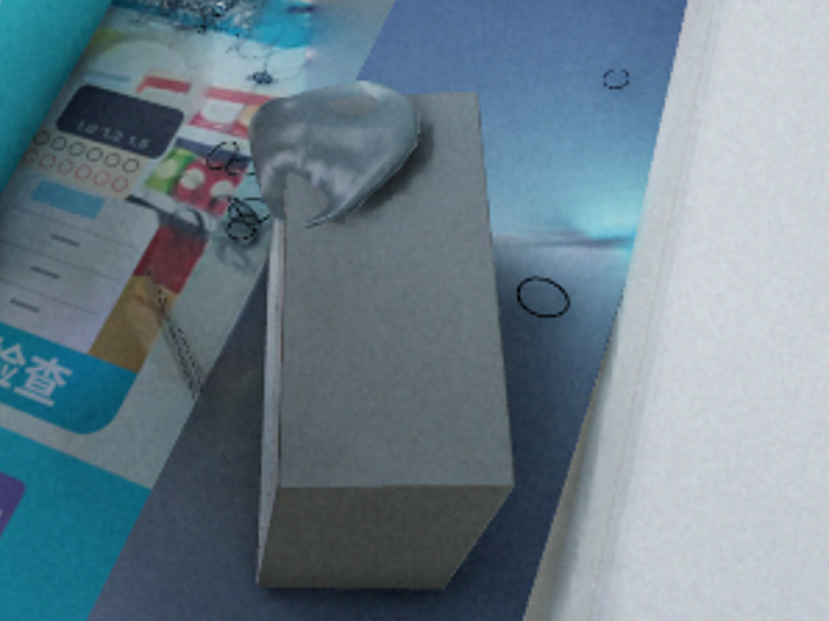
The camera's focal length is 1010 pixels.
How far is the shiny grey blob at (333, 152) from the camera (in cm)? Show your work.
Real size ≈ 7.4 cm
Endpoints: (253, 172), (419, 131)
Size in the image = √((419 − 253)² + (172 − 131)²) = 171 px
Depth = focal length × real size / size in the image = 1010 × 7.4 / 171 = 43.7 cm
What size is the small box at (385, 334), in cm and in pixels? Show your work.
Real size ≈ 17.6 cm
Endpoints: (385, 181), (385, 587)
Size in the image = 587 − 181 = 406 px
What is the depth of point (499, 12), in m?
0.624
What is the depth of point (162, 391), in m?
0.520
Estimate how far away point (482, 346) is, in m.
0.386
